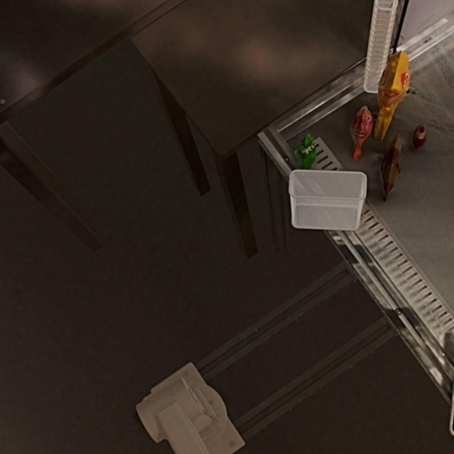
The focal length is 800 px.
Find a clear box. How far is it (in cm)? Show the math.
Position in the image: (340, 203)
Edges: (290, 198), (365, 201)
Size in the image = sqrt((365 - 290)**2 + (201 - 198)**2) = 75 px
Real size ~ 9.6 cm
Distance from the camera = focal length * real size / size in the image = 800 * 9.6 / 75 = 102.4 cm
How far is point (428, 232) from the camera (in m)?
1.153
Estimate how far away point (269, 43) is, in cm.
124.9
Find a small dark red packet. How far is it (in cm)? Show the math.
Position in the image: (419, 141)
Edges: (418, 125), (418, 148)
Size in the image = 148 - 125 = 23 px
Real size ~ 3.4 cm
Distance from the camera = focal length * real size / size in the image = 800 * 3.4 / 23 = 118.3 cm
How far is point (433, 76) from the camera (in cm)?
121.5
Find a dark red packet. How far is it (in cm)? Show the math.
Position in the image: (393, 150)
Edges: (380, 164), (400, 165)
Size in the image = sqrt((400 - 380)**2 + (165 - 164)**2) = 20 px
Real size ~ 2.8 cm
Distance from the camera = focal length * real size / size in the image = 800 * 2.8 / 20 = 112.0 cm
